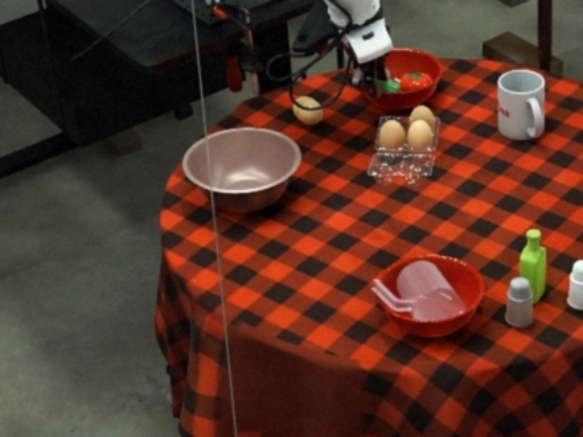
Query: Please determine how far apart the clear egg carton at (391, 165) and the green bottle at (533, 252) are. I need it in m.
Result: 0.39
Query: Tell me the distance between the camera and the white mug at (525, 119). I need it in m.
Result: 2.84
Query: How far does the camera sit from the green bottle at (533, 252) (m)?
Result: 2.45
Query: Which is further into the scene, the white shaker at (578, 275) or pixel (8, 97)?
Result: pixel (8, 97)
